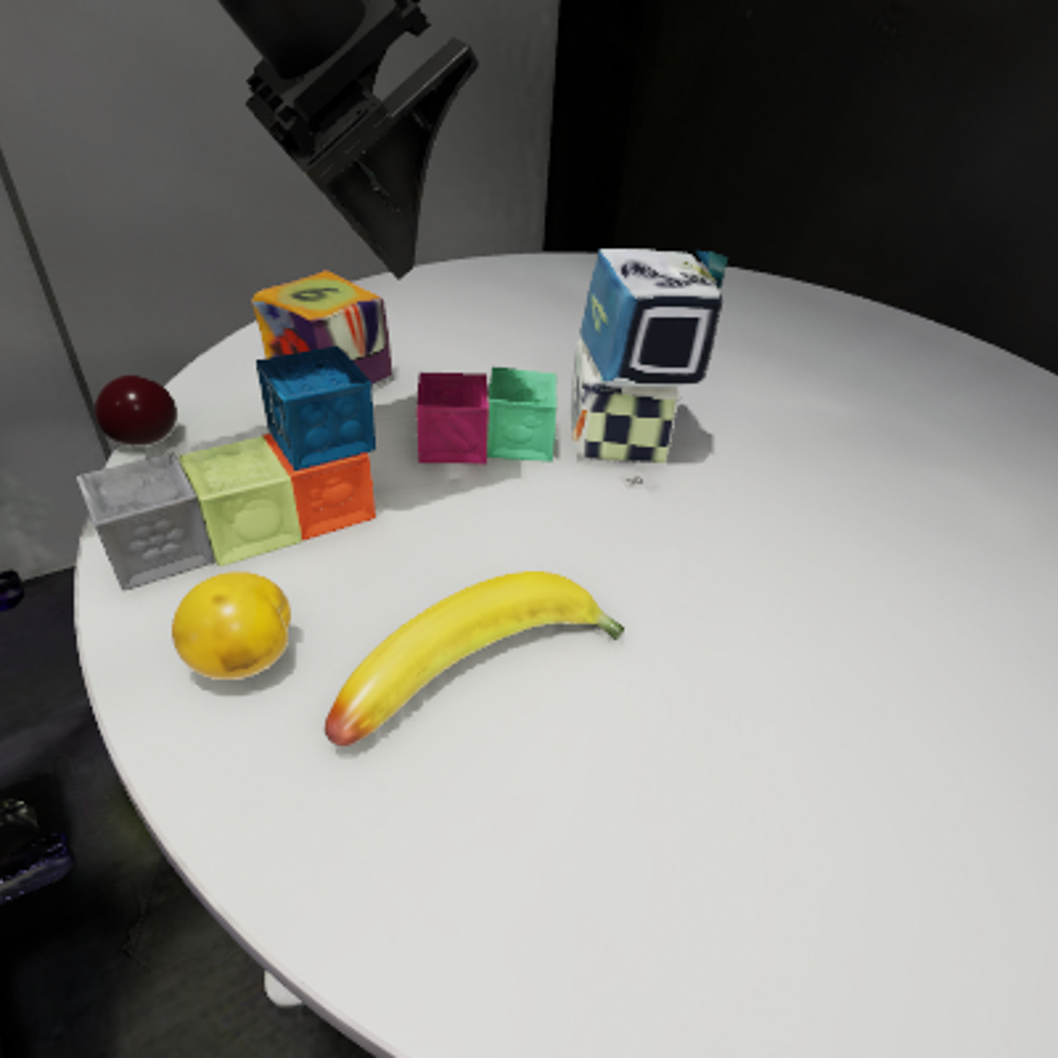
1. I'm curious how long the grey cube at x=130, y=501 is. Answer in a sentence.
In real life, the grey cube at x=130, y=501 is about 7.5 cm long.
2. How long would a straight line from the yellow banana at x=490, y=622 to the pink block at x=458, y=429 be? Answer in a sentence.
A string stretched from the yellow banana at x=490, y=622 to the pink block at x=458, y=429 would measure 20.2 cm.
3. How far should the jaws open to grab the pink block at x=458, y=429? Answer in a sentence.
For the pink block at x=458, y=429, the width is 5.4 cm.
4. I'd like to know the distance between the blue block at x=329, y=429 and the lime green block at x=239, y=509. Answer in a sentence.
distance from the blue block at x=329, y=429 to the lime green block at x=239, y=509 is roughly 7.4 cm
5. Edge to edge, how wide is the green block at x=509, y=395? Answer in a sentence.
The green block at x=509, y=395 is approximately 5.2 cm in width.
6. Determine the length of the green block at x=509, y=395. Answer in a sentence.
End to end, the green block at x=509, y=395 spans about 7.5 cm.
